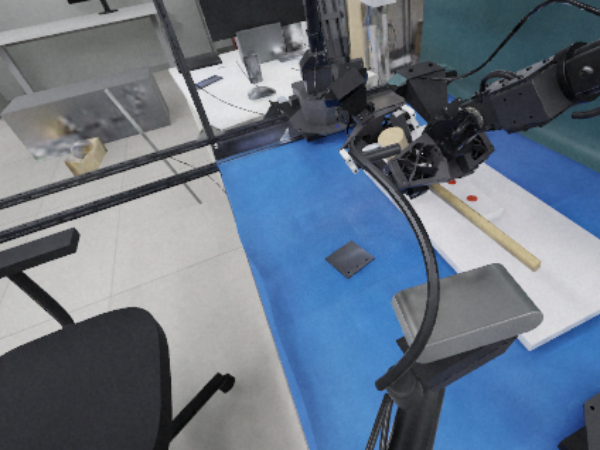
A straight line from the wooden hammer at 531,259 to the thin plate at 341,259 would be 29.7 centimetres long.
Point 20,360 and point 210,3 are 134.6 centimetres apart.
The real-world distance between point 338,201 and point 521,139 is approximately 46.4 centimetres.
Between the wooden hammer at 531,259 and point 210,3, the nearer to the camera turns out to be the wooden hammer at 531,259.
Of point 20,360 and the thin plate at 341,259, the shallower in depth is the thin plate at 341,259.
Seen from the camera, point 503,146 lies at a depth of 76.0 centimetres.
